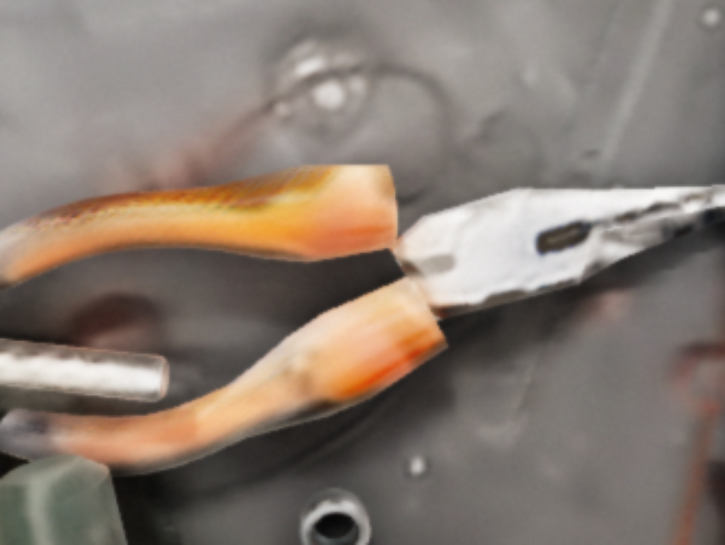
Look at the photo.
How far into the scene is the point at <717, 216>, counting from the camera? Answer: 5.9 in
Give me the range from the camera to the orange needle nose pliers at <512, 234>. Answer: 5.5 in
I'd like the distance from the camera to the point at <631, 194>. Answer: 5.7 in
